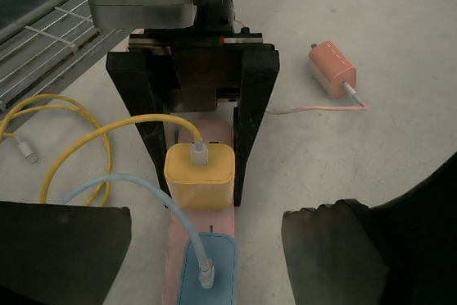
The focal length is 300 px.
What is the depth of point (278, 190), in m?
0.251
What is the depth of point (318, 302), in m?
0.070
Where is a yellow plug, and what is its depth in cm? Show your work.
Position in the image: (183, 190)
Endpoints: (164, 176), (234, 176)
Apparent span = 234 - 164 = 70 px
Real span ≈ 4.1 cm
Depth = focal length * real span / apparent span = 300 * 4.1 / 70 = 17.6 cm
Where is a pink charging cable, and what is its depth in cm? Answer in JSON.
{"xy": [363, 108], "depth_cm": 25.3}
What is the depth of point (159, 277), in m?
0.209
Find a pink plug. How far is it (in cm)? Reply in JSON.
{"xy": [331, 58], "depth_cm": 29.2}
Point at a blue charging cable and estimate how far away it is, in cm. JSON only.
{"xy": [101, 179], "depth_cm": 14.9}
